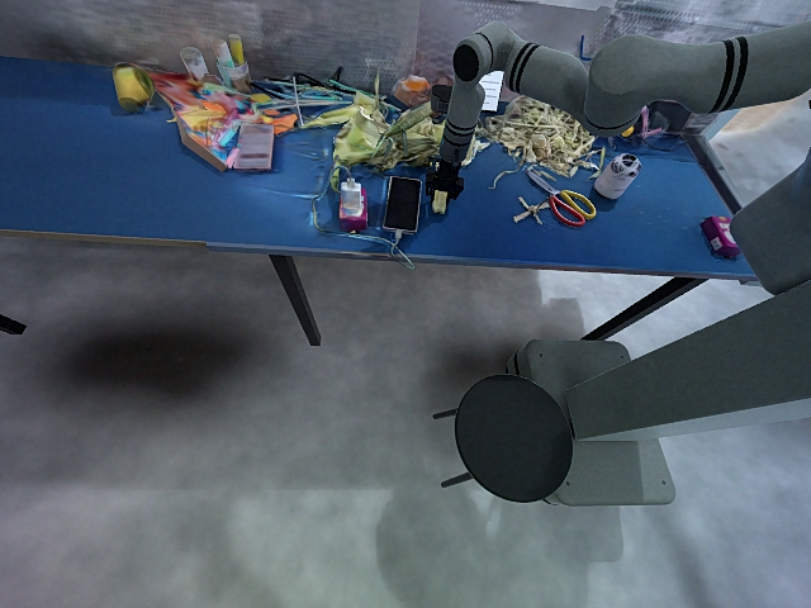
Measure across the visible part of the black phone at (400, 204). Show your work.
Physical span ≈ 7.8 cm
Edges: (386, 203), (419, 207)
Span in pixels = sqrt((419 - 386)^2 + (207 - 203)^2) = 33 px
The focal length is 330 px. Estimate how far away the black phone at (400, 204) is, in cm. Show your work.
Depth = focal length * physical span / span in pixels = 330 * 7.8 / 33 = 78.0 cm
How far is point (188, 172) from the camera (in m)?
0.772
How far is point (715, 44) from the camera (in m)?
0.350
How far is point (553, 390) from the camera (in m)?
1.101
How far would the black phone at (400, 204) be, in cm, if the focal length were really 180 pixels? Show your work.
Depth = focal length * physical span / span in pixels = 180 * 7.8 / 33 = 42.5 cm
